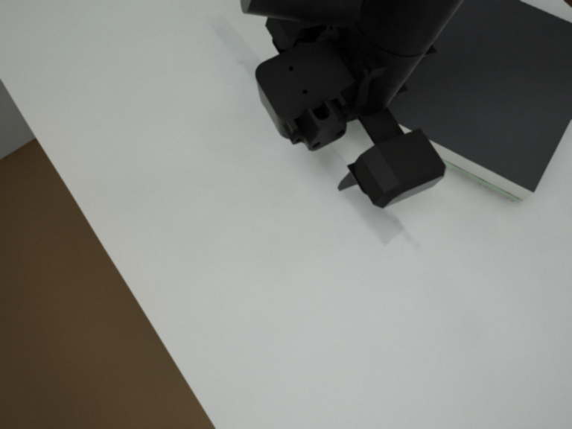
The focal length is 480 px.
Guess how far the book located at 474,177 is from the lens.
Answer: 18.6in
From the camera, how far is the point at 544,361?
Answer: 16.9in
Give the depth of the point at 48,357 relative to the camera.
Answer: 45.9in
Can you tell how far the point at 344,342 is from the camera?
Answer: 17.5in
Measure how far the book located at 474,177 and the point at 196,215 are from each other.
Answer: 11.1in
